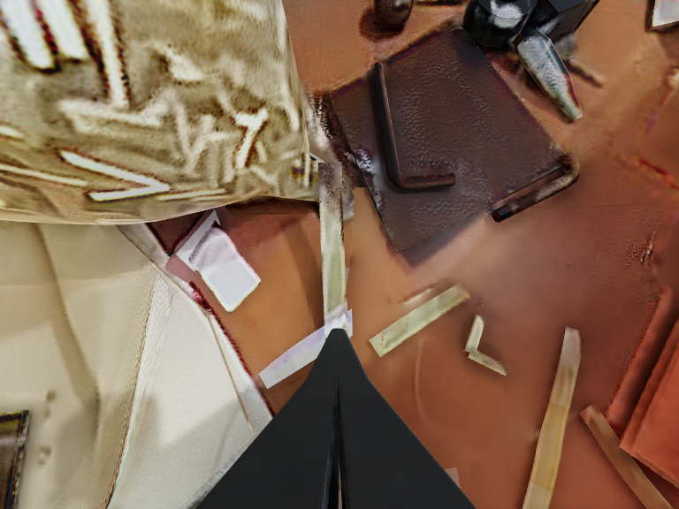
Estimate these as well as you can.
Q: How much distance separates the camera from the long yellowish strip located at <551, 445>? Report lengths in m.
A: 0.121 m.
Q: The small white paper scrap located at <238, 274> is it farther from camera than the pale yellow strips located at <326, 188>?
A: Yes.
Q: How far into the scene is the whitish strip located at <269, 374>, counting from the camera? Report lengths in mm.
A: 128 mm.
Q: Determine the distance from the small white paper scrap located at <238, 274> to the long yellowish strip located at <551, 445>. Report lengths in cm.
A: 14.4 cm.
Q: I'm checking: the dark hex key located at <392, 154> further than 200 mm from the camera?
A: No.
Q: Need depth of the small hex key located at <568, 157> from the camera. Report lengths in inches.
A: 5.6 in.
